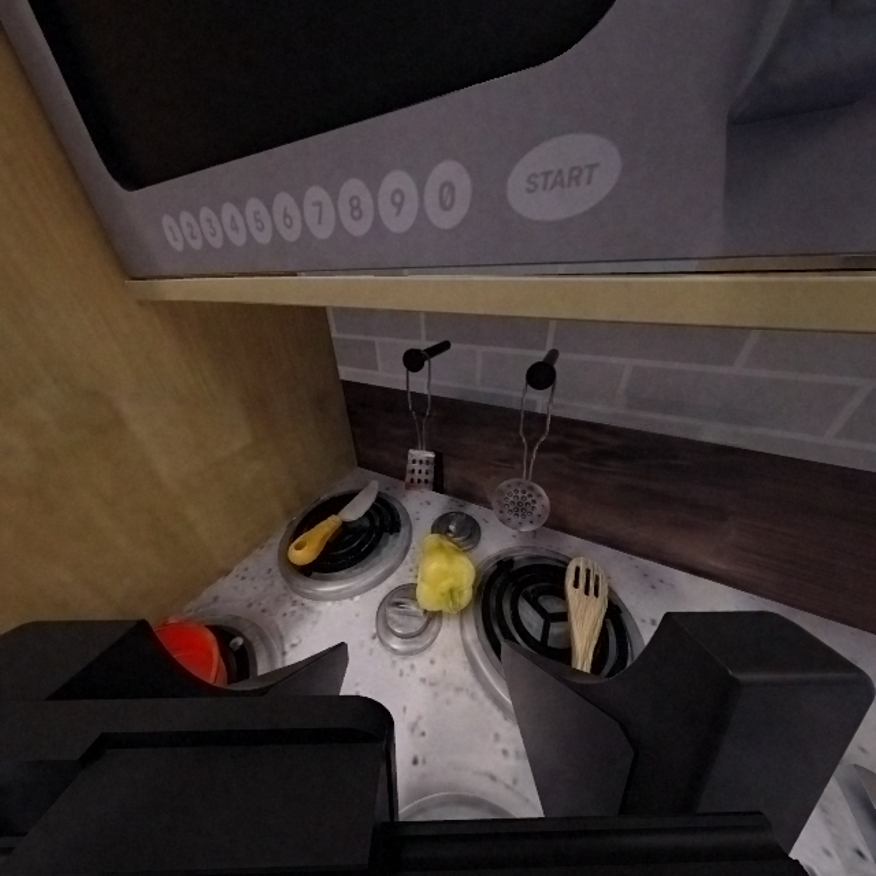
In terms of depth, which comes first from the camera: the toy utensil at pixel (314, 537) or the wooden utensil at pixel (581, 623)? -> the wooden utensil
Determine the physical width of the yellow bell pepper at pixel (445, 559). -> 5 cm
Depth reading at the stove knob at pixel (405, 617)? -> 22 cm
